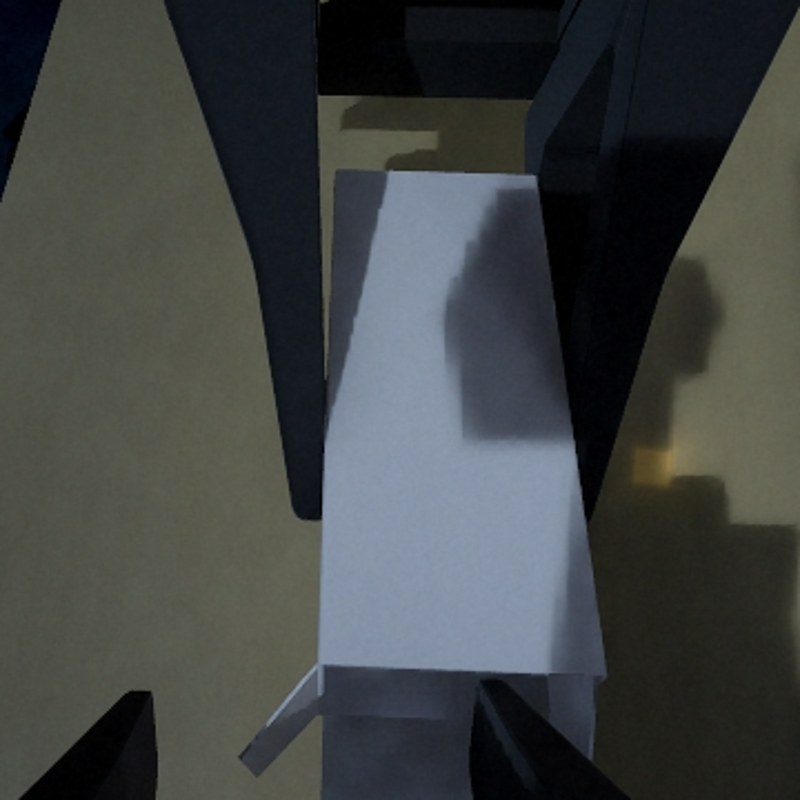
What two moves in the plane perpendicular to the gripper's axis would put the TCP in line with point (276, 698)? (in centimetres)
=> left 1.0 and down 9.3
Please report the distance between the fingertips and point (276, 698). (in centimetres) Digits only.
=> 14.2
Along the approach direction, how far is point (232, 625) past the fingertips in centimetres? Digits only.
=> 12.0
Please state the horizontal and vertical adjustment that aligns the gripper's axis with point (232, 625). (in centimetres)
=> left 2.3 and down 7.8
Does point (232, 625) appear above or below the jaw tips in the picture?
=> above
